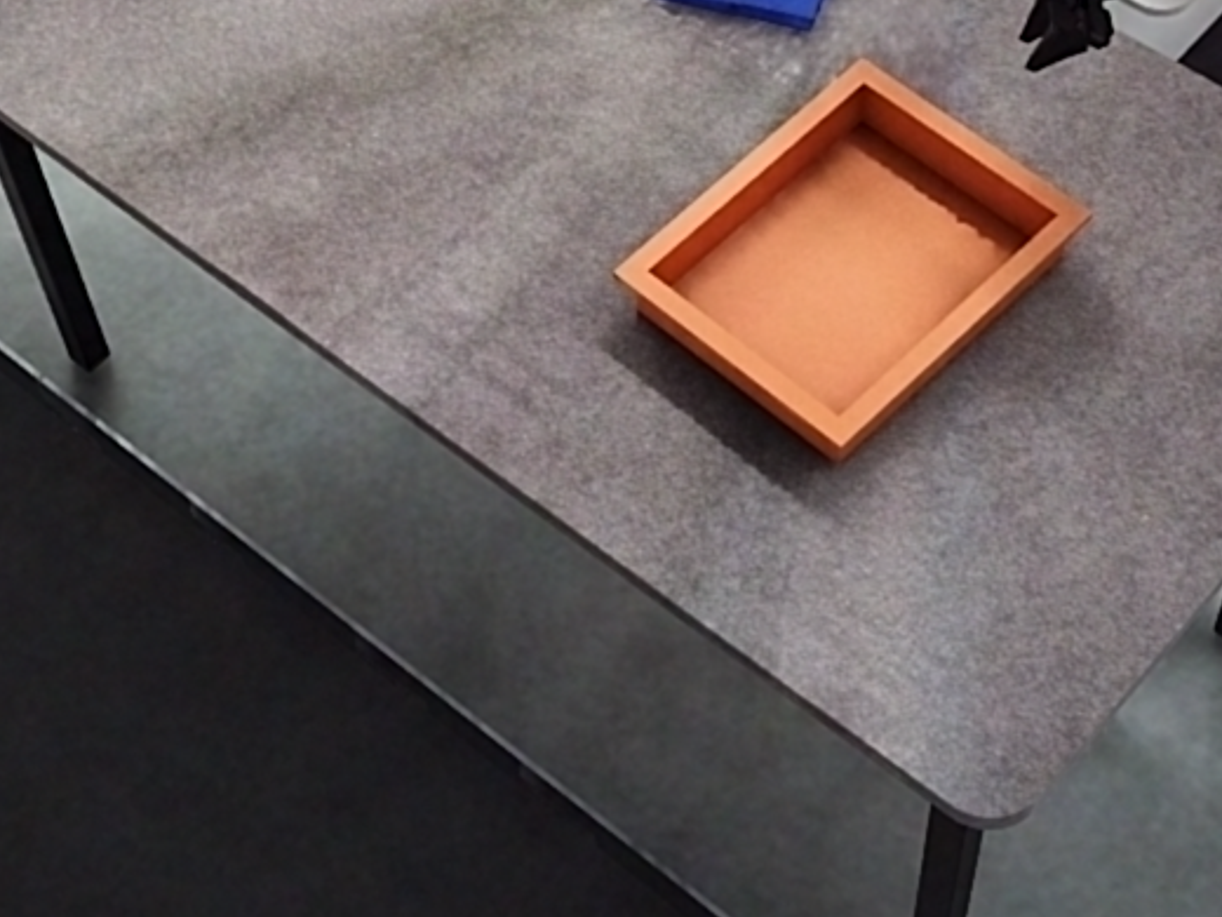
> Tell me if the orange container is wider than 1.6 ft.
Nope.
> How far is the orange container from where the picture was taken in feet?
8.1 ft.
